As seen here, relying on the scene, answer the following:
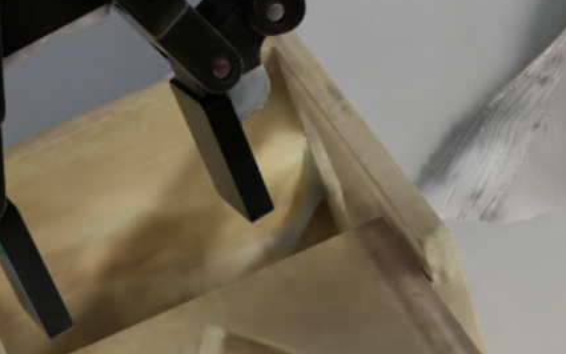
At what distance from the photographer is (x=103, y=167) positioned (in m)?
0.665

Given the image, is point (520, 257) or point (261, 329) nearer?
point (261, 329)

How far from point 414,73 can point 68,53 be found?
0.156 meters

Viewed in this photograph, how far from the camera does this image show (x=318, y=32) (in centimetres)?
94.4

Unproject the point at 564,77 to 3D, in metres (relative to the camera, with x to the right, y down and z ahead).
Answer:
(0.115, -0.041, 0.830)

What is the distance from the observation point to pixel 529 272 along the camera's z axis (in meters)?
0.759

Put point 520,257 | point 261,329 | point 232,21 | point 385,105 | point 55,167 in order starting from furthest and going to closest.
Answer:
point 385,105 > point 520,257 > point 55,167 > point 261,329 > point 232,21

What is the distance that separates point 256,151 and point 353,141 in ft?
0.270

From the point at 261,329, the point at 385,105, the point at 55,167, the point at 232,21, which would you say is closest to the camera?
the point at 232,21

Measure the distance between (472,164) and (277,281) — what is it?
251mm

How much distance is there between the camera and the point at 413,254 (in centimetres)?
57.2

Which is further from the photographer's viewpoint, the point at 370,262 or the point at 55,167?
the point at 55,167

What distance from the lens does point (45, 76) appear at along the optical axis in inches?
35.77

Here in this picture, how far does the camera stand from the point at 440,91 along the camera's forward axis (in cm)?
87.5

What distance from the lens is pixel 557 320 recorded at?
73.3cm

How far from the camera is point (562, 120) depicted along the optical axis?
2.665 feet

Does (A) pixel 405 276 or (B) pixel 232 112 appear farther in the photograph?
(A) pixel 405 276

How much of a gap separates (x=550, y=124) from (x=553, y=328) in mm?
113

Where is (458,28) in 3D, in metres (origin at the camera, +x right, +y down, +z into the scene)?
(0.079, -0.067, 0.912)

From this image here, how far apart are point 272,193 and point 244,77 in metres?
0.194

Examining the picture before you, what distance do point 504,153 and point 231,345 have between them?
0.907 ft

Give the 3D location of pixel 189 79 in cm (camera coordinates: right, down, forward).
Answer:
(-2.3, -2.4, 49.6)

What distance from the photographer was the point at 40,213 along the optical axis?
2.186 ft
